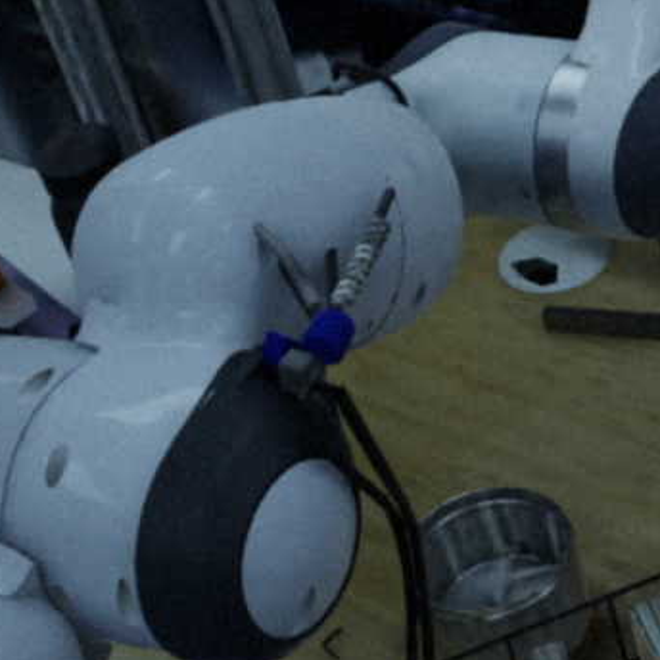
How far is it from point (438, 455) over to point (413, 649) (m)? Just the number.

0.83

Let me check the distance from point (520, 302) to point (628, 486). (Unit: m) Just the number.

0.24

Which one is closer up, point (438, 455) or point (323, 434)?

point (323, 434)

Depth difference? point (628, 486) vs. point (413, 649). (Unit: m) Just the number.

0.75

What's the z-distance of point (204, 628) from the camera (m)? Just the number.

0.90

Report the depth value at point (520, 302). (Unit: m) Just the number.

1.94

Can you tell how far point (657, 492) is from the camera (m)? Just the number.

1.74

